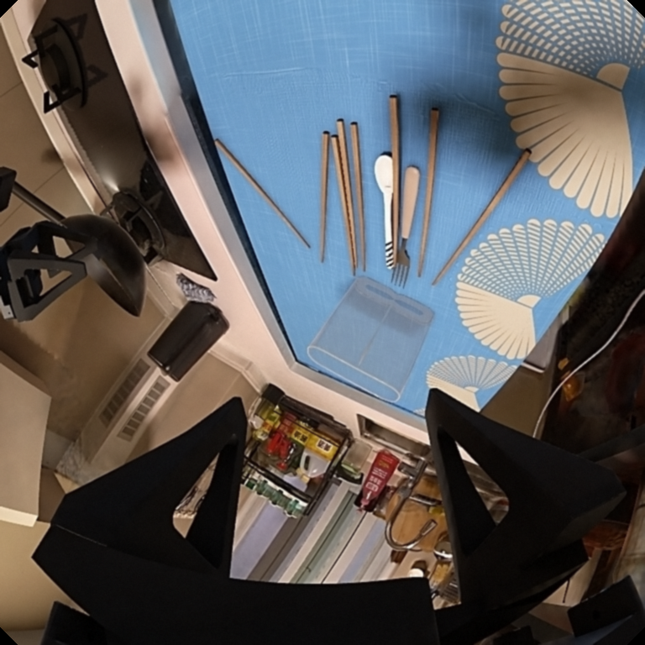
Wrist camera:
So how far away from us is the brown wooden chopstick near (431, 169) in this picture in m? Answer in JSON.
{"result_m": 0.269}
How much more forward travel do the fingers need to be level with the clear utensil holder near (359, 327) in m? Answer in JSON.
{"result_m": 0.288}
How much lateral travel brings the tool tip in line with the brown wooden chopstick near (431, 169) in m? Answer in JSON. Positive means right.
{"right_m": 0.105}
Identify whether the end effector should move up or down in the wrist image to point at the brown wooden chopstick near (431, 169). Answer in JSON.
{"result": "up"}
